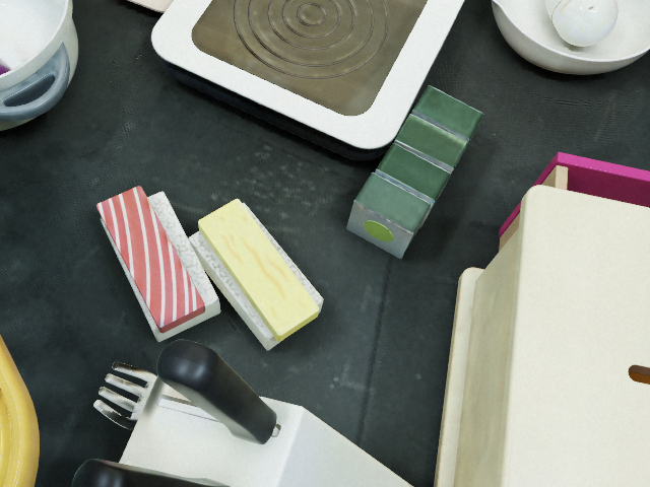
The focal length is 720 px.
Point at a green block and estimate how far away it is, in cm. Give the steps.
Location: (385, 224)
Edge pixels: (355, 197), (417, 231)
Span in the image = √((417 - 355)² + (231 - 197)²) = 71 px
Actual span ≈ 3.7 cm
Depth = focal length × actual span / span in the image = 720 × 3.7 / 71 = 37.5 cm
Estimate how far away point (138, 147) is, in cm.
42.0
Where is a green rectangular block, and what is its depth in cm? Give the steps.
Location: (436, 141)
Edge pixels: (402, 126), (459, 157)
Span in the image = √((459 - 402)² + (157 - 126)²) = 65 px
Actual span ≈ 3.6 cm
Depth = focal length × actual span / span in the image = 720 × 3.6 / 65 = 39.9 cm
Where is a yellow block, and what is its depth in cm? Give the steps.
Location: (267, 285)
Edge pixels: (216, 210), (300, 327)
Span in the image = √((300 - 216)² + (327 - 210)²) = 144 px
Actual span ≈ 7.6 cm
Depth = focal length × actual span / span in the image = 720 × 7.6 / 144 = 38.0 cm
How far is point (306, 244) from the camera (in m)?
0.406
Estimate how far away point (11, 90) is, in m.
0.370
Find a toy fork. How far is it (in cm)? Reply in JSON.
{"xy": [114, 378], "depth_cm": 28.4}
